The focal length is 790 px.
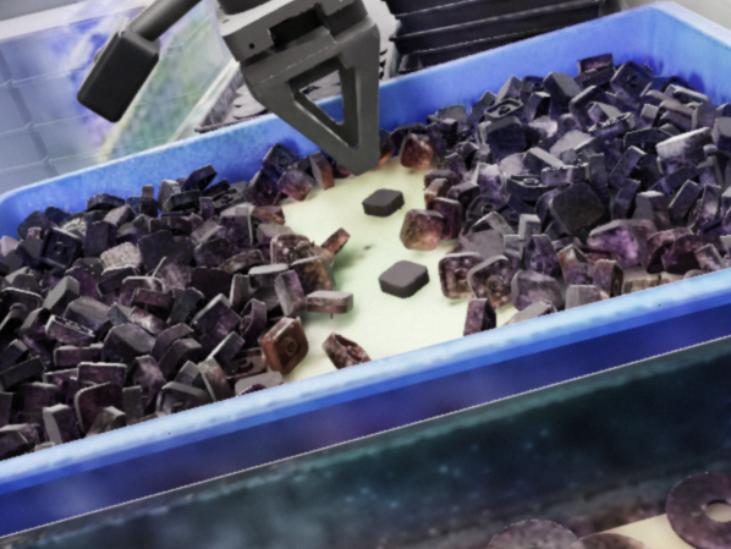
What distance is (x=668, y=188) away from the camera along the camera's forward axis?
0.357 meters

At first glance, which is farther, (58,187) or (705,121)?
(58,187)

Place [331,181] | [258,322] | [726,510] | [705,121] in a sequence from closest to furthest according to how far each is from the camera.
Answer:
[726,510] → [258,322] → [705,121] → [331,181]

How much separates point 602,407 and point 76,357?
0.746 ft

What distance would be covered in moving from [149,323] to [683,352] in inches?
8.86

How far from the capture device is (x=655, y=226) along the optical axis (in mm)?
349

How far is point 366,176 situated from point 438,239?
0.117 metres

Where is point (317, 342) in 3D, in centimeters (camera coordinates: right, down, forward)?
(-2.2, 3.1, 35.8)

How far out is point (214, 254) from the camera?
41.0cm

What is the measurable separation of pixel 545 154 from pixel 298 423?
0.201 metres

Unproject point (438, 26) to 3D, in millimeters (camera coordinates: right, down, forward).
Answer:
(50, -171, 541)

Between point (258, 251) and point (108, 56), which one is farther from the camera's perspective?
point (258, 251)

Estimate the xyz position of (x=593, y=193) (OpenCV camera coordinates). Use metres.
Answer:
(0.103, -0.037, 0.359)

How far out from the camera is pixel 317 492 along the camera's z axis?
0.234 meters

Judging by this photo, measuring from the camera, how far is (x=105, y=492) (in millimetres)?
283

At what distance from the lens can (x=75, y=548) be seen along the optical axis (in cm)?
23.4

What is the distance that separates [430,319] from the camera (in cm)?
35.2

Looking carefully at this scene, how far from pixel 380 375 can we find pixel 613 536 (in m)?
0.083

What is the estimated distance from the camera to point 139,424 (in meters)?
0.265

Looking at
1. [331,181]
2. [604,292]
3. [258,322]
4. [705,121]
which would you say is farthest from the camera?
[331,181]

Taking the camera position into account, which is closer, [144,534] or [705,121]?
[144,534]

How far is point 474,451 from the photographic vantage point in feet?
0.765

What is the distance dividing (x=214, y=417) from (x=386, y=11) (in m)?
0.642
